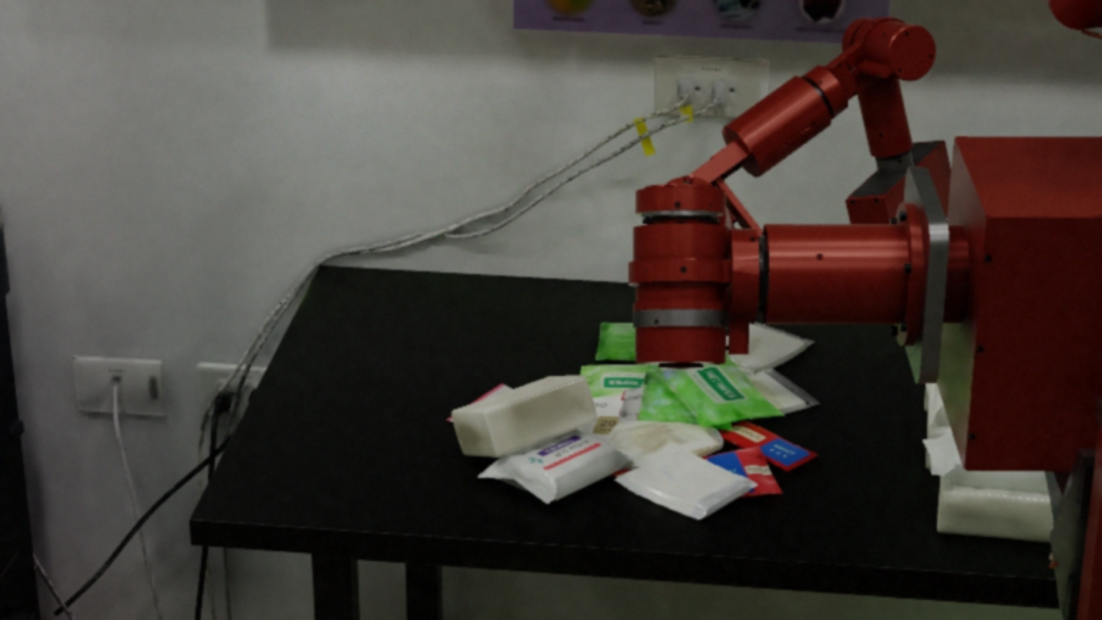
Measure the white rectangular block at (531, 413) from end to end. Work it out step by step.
Real size ≈ 14.6 cm
Opposite edges: (457, 440), (590, 393)
Size in the image = √((590 − 457)² + (440 − 393)²) = 141 px
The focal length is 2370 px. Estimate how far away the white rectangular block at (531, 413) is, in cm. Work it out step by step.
Depth = focal length × real size ÷ size in the image = 2370 × 14.6 ÷ 141 = 245.4 cm
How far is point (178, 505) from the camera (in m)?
3.034
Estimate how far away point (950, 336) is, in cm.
199.3
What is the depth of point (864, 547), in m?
2.280
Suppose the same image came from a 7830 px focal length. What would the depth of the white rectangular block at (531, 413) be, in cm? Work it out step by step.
Depth = focal length × real size ÷ size in the image = 7830 × 14.6 ÷ 141 = 810.8 cm
